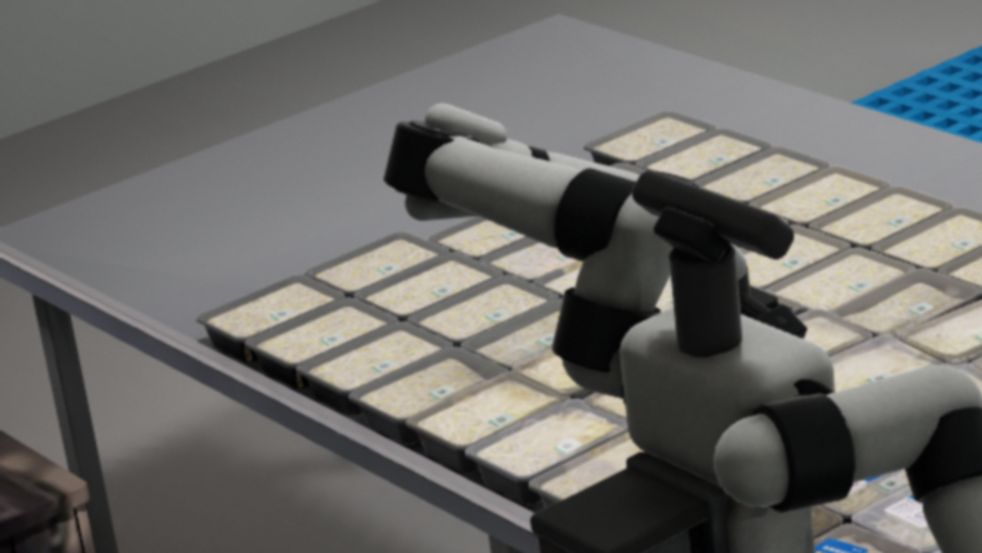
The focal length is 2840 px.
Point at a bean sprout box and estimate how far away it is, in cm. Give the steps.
Position in the image: (394, 395)
Endpoints: (367, 424), (498, 364)
Apparent span = √((498 - 367)² + (424 - 364)²) = 144 px
Real span ≈ 18.8 cm
Distance = focal length · real span / apparent span = 2840 · 18.8 / 144 = 370.8 cm
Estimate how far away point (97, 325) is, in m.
4.139
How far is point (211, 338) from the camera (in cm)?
394.5
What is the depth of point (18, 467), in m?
4.134
